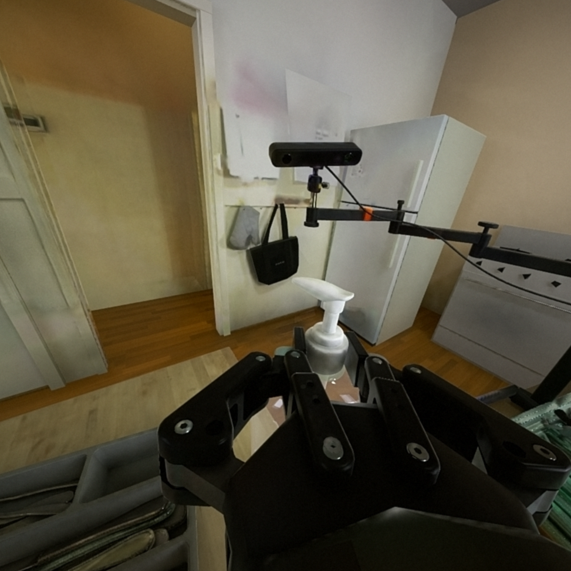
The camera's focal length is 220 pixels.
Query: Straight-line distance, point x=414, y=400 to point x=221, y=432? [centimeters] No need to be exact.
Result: Approx. 10 cm.
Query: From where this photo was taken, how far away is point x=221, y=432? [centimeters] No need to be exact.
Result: Approx. 7 cm.
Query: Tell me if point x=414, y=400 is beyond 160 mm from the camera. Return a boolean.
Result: False
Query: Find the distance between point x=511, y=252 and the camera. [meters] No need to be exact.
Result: Approx. 0.48 m.
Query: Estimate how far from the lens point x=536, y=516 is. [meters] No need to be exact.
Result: Approx. 0.07 m.
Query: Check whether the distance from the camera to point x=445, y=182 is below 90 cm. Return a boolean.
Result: False
